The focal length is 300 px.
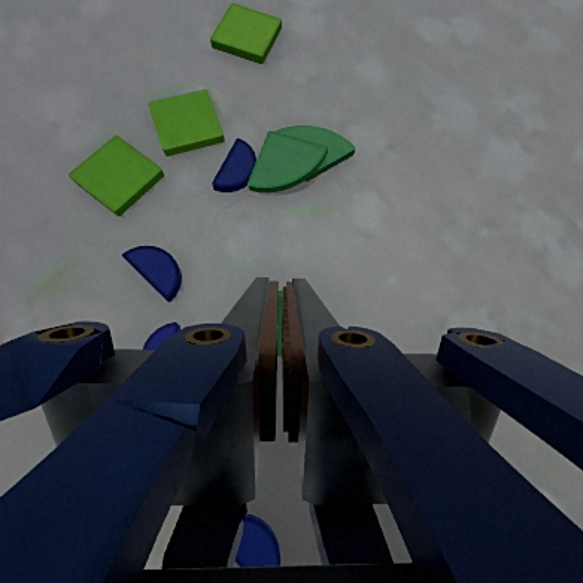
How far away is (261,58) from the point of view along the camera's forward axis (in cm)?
16.1

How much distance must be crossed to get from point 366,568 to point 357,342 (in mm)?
29

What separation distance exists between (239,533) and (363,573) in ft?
0.107

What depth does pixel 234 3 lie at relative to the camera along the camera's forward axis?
0.173 metres

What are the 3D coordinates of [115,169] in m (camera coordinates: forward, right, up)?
(0.132, -0.069, 0.043)

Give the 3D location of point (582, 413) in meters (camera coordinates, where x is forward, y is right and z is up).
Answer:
(0.025, 0.026, -0.012)

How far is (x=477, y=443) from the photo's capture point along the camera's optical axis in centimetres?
2.1

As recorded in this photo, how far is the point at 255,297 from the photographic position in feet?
0.253

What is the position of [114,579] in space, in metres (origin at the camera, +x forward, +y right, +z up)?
(0.012, -0.009, -0.014)

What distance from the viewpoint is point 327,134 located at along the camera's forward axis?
14.3 cm

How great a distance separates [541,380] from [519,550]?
23 mm

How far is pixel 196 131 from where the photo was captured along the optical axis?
0.141 meters

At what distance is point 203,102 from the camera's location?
0.148 meters

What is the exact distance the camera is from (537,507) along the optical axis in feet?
0.052

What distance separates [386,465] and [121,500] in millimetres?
18

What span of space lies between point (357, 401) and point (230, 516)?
0.104ft

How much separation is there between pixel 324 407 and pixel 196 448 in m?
0.019

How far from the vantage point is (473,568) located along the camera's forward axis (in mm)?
12
